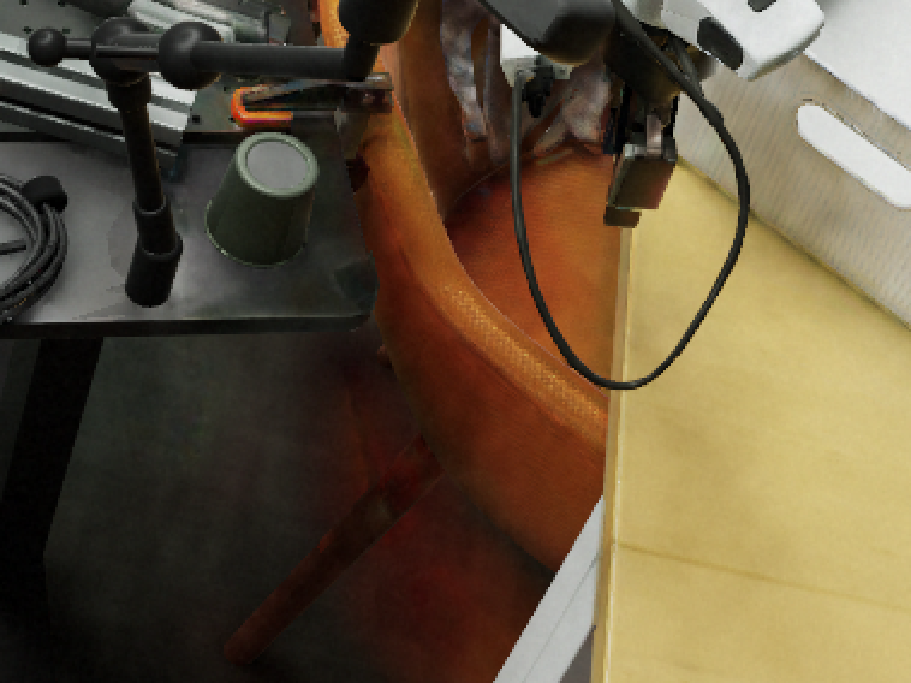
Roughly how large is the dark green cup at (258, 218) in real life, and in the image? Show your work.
Real size: about 8.4 cm
Endpoints: (237, 262), (297, 142)
Size in pixels = sqrt((297 - 237)^2 + (262 - 142)^2) = 134 px
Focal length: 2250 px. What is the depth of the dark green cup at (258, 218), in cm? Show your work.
Distance from the camera = focal length * real size / size in pixels = 2250 * 8.4 / 134 = 141.0 cm
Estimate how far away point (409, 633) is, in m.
2.145
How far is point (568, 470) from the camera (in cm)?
158.7
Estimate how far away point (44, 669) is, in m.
2.002
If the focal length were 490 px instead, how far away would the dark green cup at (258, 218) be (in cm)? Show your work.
Distance from the camera = focal length * real size / size in pixels = 490 * 8.4 / 134 = 30.7 cm
